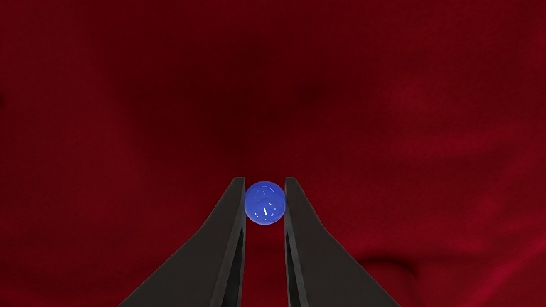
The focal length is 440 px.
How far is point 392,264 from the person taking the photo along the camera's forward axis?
239mm

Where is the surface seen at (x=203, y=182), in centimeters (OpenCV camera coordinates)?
(-3.3, 1.4, 21.0)

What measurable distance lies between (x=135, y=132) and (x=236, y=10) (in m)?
0.072

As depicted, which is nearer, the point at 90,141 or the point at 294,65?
the point at 294,65

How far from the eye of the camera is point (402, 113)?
18.1 centimetres

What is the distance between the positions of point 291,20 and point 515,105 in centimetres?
9.7

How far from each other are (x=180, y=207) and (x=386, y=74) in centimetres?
11.8

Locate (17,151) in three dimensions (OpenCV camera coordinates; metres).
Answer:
(-0.116, -0.001, 0.201)

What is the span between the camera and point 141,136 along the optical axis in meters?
0.193

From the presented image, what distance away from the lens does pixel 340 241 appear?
9.21 inches

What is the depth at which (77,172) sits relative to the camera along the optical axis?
0.684 feet

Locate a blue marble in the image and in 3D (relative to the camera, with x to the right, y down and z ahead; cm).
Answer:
(272, 203), at (0.0, 1.5, 13.2)

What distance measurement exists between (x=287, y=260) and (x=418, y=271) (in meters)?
0.149

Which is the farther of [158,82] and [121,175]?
[121,175]

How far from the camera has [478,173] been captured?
201 millimetres

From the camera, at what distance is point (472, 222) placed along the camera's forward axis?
221 mm

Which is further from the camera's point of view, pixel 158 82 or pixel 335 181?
pixel 335 181

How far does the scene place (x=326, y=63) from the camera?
168 millimetres
